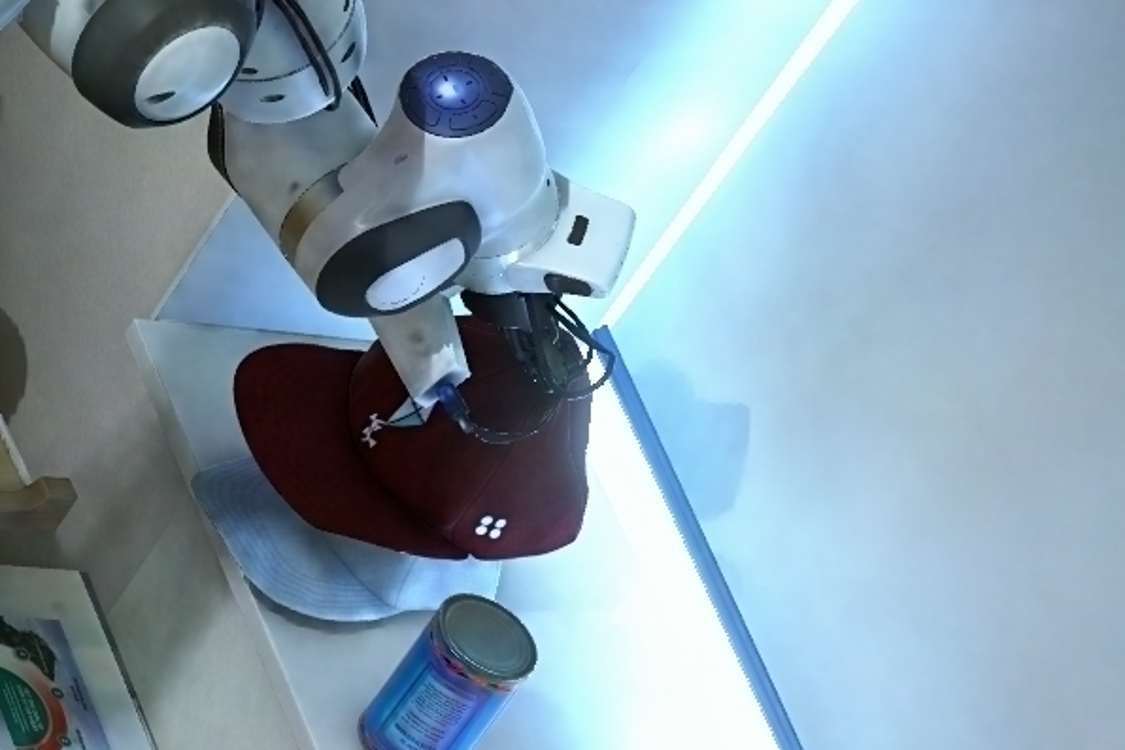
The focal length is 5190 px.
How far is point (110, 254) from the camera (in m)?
3.694
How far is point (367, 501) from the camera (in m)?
3.483
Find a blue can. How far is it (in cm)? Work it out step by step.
Pixel: (395, 728)
Endpoints: (402, 657), (492, 725)
Apparent size = √((492 - 402)² + (725 - 657)²) = 113 px
Physical size ≈ 7.4 cm
Distance = focal length × physical size / apparent size = 5190 × 7.4 / 113 = 339.9 cm
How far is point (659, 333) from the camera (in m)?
3.783
